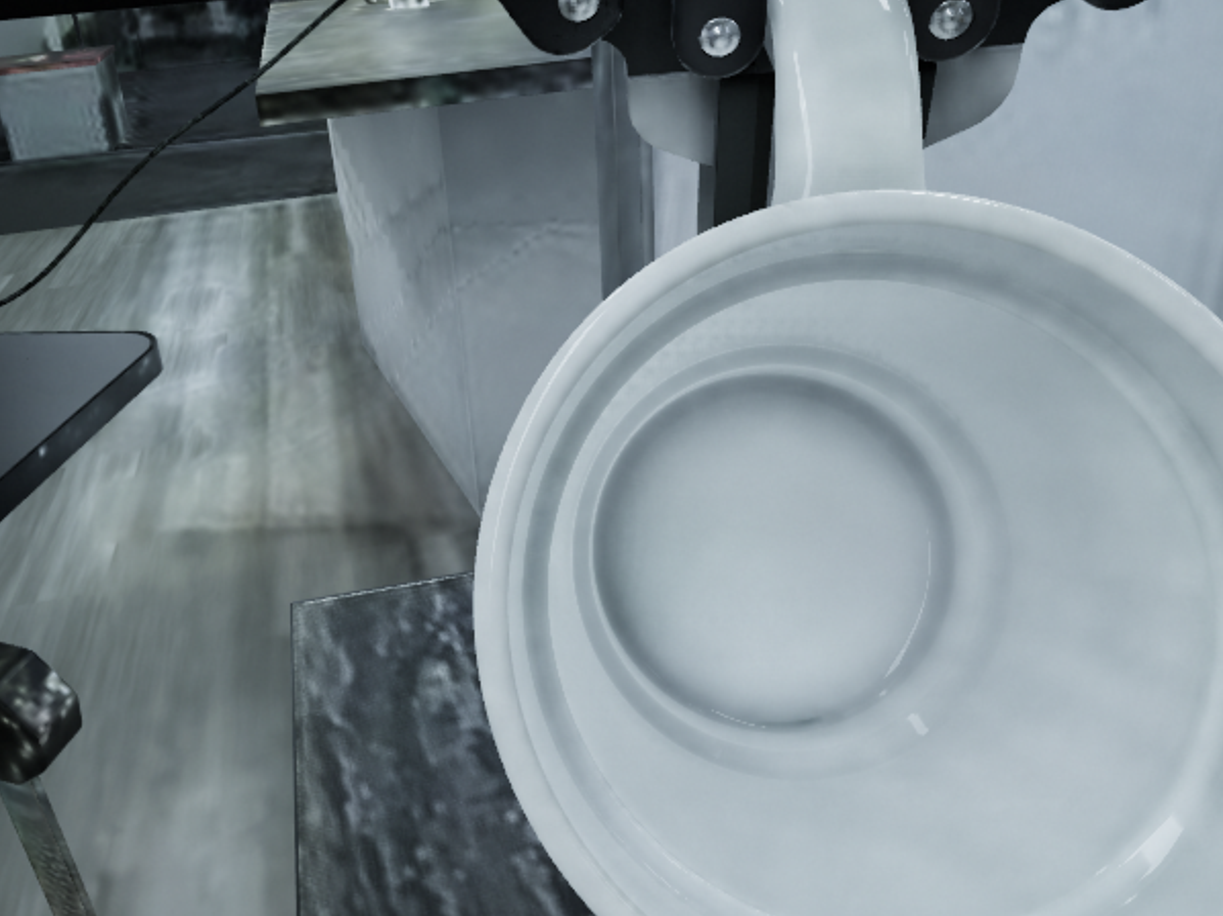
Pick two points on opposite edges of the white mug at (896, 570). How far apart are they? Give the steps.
Real size ≈ 8.7 cm
Endpoints: (570, 883), (1189, 292)
Size in the image = √((1189 - 570)² + (883 - 292)²) = 856 px
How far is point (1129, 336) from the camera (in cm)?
11.5
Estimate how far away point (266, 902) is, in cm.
139.2
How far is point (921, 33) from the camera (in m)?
0.136
